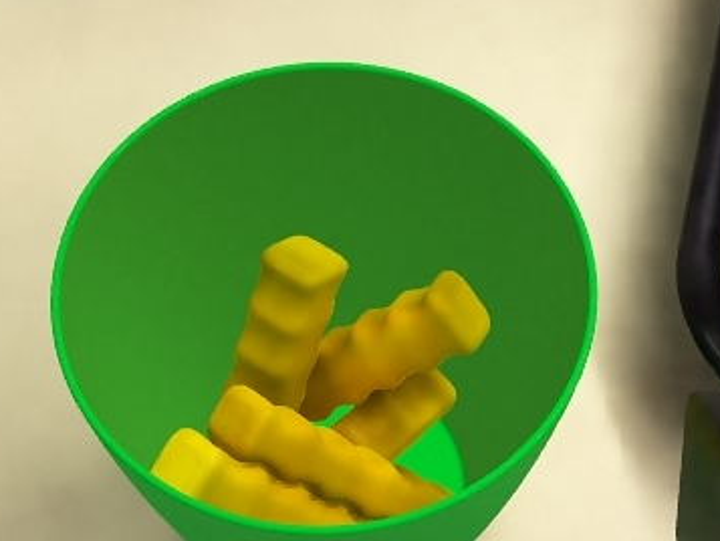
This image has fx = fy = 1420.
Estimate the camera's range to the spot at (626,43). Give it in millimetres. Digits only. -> 326
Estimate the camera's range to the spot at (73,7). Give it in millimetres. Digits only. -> 333
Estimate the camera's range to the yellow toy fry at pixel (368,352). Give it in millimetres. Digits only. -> 248
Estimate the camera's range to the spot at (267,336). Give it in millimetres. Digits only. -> 243
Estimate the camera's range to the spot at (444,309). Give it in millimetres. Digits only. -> 237
